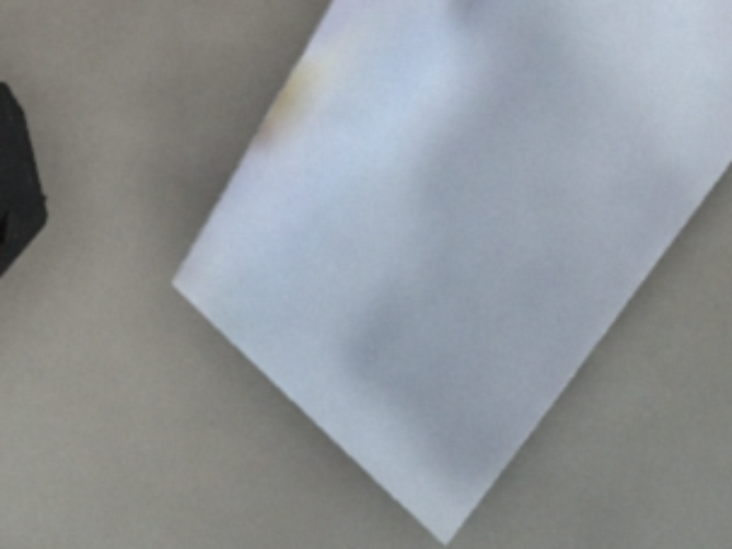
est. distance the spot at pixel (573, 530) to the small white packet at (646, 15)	0.063 m
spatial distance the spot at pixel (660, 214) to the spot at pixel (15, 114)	0.063 m
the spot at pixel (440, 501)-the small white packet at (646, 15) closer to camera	the small white packet at (646, 15)
